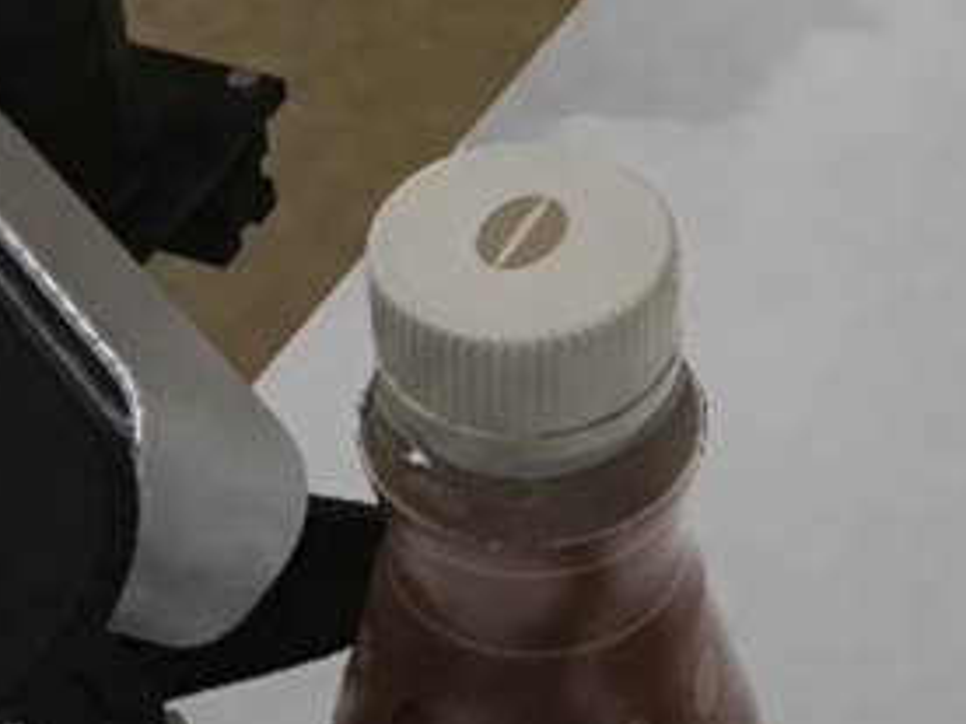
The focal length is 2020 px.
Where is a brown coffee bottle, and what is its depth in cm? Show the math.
Pixel: (582, 669)
Opposite edges: (360, 615), (727, 615)
Size in the image = 727 − 360 = 367 px
Physical size ≈ 4.3 cm
Distance from the camera = focal length × physical size ÷ size in the image = 2020 × 4.3 ÷ 367 = 23.7 cm
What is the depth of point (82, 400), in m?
0.144
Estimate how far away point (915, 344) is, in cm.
42.2
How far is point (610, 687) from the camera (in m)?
0.220
